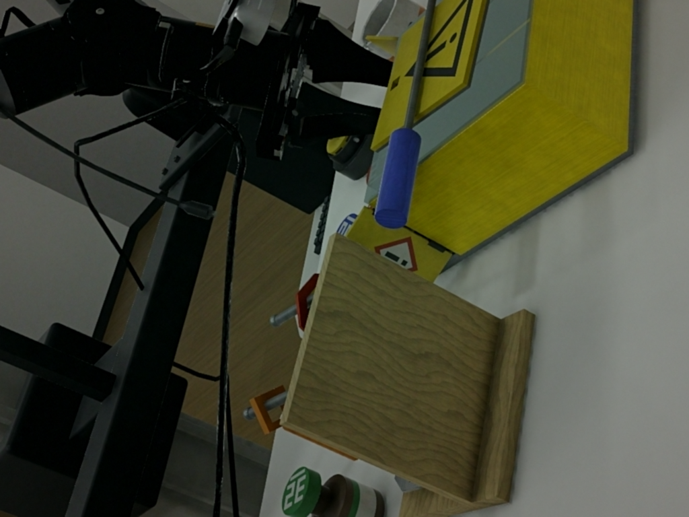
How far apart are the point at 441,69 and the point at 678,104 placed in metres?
0.154

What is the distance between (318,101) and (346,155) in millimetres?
210

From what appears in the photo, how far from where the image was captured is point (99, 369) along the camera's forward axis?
3.490 feet

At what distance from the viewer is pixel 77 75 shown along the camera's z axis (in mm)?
782

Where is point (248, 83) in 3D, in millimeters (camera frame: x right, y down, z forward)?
(-72, -132, 780)

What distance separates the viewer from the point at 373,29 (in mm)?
1030

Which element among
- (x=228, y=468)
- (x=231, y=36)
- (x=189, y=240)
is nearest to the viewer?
(x=231, y=36)

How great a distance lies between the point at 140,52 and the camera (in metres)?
0.781

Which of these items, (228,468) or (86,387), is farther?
(228,468)

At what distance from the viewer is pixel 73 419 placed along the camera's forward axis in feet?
3.784

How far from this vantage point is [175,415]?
4.029ft

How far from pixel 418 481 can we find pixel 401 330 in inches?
3.40

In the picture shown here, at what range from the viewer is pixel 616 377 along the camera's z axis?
0.545m

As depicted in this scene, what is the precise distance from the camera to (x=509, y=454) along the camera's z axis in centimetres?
58.6

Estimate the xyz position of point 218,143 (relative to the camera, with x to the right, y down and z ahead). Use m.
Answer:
(-0.153, -0.139, 1.260)

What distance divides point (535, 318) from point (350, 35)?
1398mm

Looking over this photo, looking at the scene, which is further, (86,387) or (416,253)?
(86,387)
